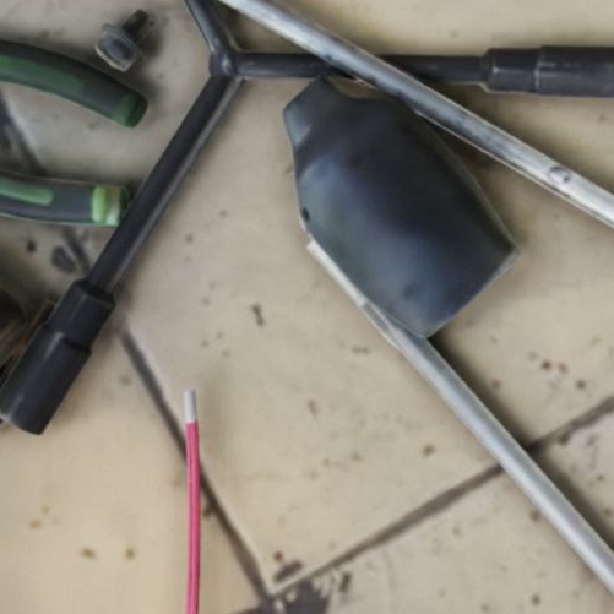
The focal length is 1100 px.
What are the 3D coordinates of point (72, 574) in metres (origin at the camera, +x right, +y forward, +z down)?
(-0.077, 0.378, 0.089)

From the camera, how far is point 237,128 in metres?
0.37

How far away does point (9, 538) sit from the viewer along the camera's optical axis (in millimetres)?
381

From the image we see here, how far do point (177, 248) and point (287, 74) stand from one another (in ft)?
0.23

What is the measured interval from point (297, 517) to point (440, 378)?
0.221 ft

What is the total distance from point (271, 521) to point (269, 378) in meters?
0.05

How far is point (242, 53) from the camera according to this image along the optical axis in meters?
0.36

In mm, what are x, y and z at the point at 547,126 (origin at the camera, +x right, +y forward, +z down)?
(81, 362, -61)

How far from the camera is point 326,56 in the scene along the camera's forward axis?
352 mm

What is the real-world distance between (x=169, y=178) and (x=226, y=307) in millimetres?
47

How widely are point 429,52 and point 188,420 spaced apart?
5.78 inches

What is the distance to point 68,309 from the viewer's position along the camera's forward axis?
364 millimetres

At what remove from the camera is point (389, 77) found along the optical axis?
348 mm

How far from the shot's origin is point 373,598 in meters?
0.37

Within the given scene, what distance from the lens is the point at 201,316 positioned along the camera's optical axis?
1.229ft

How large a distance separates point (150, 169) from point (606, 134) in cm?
15.5

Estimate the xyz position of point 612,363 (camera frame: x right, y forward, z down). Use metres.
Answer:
(0.101, 0.358, 0.019)

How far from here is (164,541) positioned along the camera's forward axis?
37.5 cm
